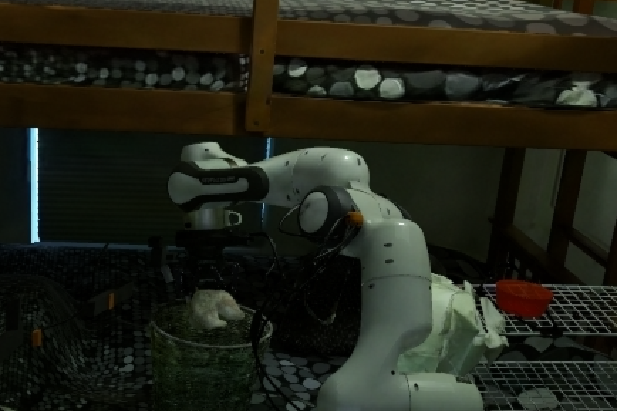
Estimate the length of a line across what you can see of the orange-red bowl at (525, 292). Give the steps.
True size ≈ 10.7 cm
Opposite edges: (496, 292), (548, 305)
Size in the image = √((548 - 496)² + (305 - 292)²) = 54 px
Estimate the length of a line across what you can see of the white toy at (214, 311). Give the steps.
True size ≈ 7.9 cm
Opposite edges: (213, 328), (217, 290)
Size in the image = √((217 - 213)² + (328 - 290)²) = 38 px
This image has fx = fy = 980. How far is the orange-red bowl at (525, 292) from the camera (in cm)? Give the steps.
Distance from the camera = focal length × true size / size in the image = 980 × 10.7 / 54 = 194.2 cm
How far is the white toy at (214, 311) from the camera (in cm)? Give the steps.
Distance from the camera = focal length × true size / size in the image = 980 × 7.9 / 38 = 203.7 cm
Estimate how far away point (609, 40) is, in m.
2.126
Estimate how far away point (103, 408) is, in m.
2.223
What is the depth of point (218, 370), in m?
2.005
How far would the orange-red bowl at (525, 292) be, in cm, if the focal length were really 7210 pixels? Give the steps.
Distance from the camera = focal length × true size / size in the image = 7210 × 10.7 / 54 = 1428.6 cm
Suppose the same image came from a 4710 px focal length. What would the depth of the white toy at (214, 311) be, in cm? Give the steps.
Distance from the camera = focal length × true size / size in the image = 4710 × 7.9 / 38 = 979.2 cm
